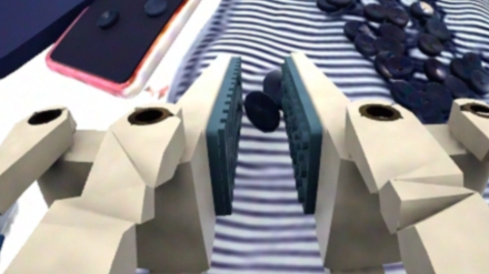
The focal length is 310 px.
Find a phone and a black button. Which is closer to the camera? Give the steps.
Phone: at (93, 62), depth ≈ 14.7 cm
Black button: at (267, 112), depth ≈ 10.3 cm
Compare the depths: 10.3 < 14.7
Closer: black button
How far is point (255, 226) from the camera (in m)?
0.101
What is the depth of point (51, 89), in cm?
15.2
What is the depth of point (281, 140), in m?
0.122
